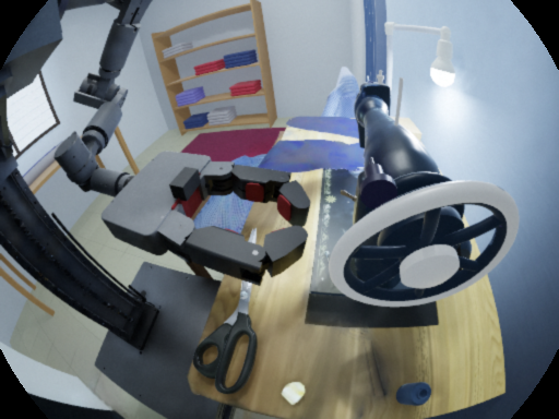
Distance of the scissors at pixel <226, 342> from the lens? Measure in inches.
8.4 inches
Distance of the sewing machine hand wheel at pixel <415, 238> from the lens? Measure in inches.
4.8 inches
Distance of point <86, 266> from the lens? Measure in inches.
15.4 inches
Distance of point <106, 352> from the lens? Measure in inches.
18.7 inches
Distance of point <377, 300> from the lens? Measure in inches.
6.5 inches
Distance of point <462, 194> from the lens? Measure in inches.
2.9 inches
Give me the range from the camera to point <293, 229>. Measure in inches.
9.6 inches
